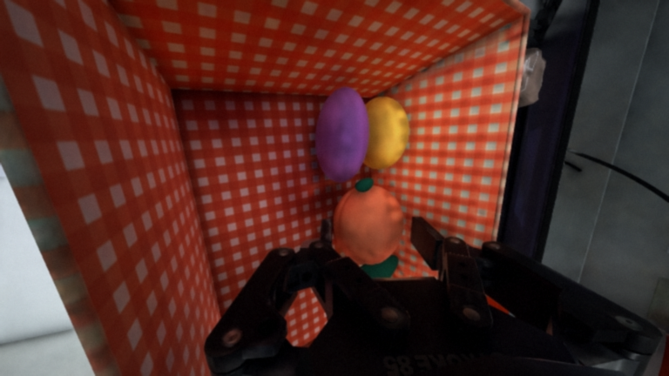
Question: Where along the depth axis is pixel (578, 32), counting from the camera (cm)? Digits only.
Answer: 16.8

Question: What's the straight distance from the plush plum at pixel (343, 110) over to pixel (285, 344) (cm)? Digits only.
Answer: 11.1

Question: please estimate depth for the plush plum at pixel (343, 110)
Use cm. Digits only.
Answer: 12.2

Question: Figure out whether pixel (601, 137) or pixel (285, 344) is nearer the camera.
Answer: pixel (285, 344)

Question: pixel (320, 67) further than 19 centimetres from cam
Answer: No

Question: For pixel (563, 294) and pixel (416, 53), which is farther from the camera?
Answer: pixel (416, 53)

